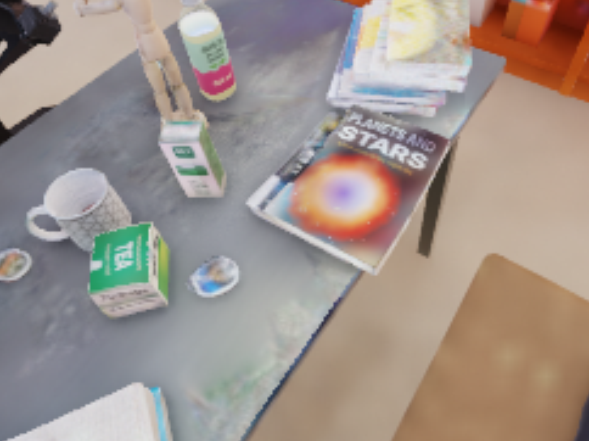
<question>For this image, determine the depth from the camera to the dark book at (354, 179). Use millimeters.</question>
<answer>~692 millimetres.</answer>
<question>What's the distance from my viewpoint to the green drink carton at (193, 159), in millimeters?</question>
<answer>~690 millimetres.</answer>
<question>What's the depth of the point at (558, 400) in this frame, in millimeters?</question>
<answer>~843 millimetres.</answer>
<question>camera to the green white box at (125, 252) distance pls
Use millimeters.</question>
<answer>~647 millimetres.</answer>
